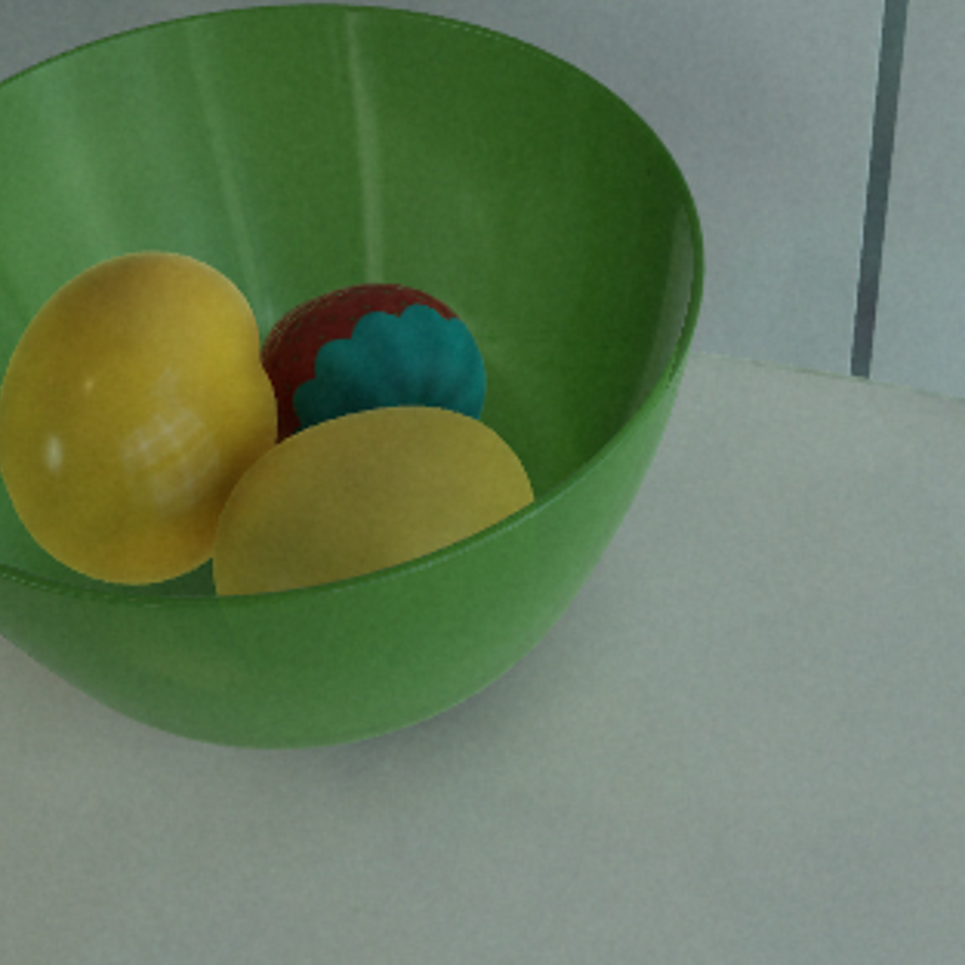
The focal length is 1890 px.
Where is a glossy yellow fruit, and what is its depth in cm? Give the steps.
Position in the image: (109, 500)
Edges: (55, 557), (215, 268)
Span in the image = √((215 - 55)² + (557 - 268)²) = 330 px
True span ≈ 6.1 cm
Depth = focal length × true span / span in the image = 1890 × 6.1 / 330 = 34.9 cm
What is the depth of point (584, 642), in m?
0.37
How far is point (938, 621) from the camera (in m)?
0.37
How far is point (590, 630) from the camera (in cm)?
37.2
